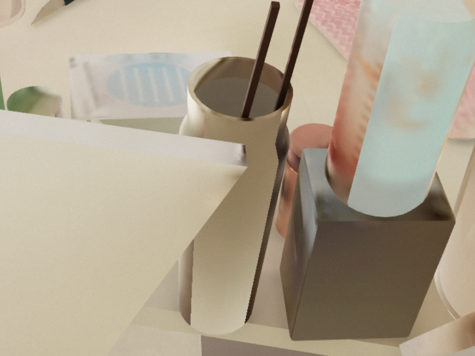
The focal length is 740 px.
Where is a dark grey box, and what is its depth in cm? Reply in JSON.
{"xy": [331, 252], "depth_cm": 42.2}
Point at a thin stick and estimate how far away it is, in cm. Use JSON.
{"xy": [269, 22], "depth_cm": 30.9}
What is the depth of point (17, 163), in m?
0.30
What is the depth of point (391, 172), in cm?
38.5
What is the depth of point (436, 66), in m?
0.34
